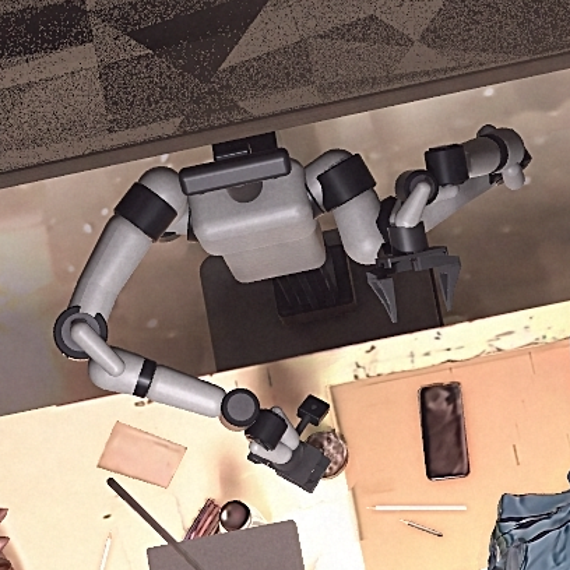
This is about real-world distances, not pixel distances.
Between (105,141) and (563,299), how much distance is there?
3.156m

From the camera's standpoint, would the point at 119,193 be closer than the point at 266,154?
No

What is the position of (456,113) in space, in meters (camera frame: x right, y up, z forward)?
(0.373, 0.372, 5.692)

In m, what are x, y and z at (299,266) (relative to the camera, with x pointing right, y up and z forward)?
(0.026, 0.033, 4.612)

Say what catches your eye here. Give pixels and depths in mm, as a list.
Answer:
- tan cardboard sheet (384, 458): 4581 mm
- dark rounded rectangular block (436, 425): 4569 mm
- thin pinkish rectangular sheet (122, 446): 4649 mm

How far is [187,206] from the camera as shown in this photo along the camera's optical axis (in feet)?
14.148

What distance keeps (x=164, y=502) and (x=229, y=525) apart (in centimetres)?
32.2

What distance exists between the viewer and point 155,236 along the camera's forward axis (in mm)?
4201

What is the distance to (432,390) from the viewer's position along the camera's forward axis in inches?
180.58

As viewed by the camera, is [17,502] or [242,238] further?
[17,502]

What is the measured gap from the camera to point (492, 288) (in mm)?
5577

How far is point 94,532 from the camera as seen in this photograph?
4.617 metres

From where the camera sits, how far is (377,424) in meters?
4.599

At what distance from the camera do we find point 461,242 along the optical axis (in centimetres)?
561.3

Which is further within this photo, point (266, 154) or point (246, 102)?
point (266, 154)

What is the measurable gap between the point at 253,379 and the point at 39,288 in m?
1.174

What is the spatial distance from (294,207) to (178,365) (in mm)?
1416

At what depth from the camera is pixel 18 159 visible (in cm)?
249.9
